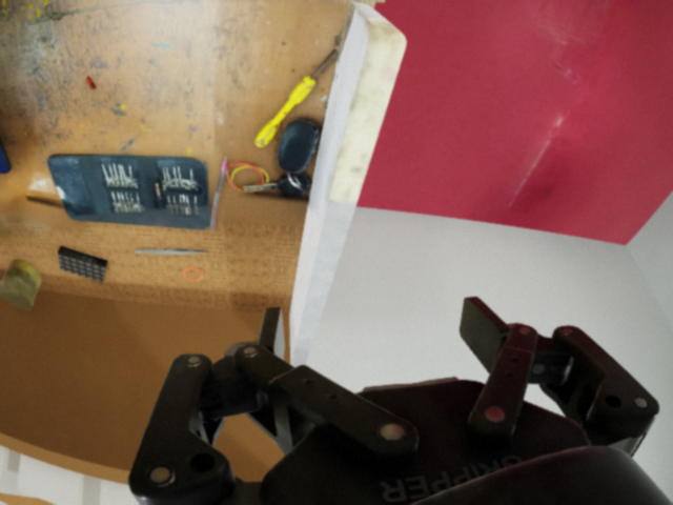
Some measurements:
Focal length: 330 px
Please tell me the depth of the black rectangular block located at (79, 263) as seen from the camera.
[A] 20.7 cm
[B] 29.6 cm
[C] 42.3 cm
[C] 42.3 cm
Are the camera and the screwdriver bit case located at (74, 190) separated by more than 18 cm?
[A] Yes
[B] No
[A] Yes
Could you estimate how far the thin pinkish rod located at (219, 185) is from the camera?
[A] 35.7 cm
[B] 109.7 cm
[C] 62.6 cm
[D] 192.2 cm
[A] 35.7 cm
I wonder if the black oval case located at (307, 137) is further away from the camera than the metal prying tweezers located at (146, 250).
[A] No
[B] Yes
[A] No
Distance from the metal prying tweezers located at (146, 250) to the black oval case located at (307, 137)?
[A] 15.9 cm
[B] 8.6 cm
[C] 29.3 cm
[C] 29.3 cm
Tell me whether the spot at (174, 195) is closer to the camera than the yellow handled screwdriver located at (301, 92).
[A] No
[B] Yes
[A] No
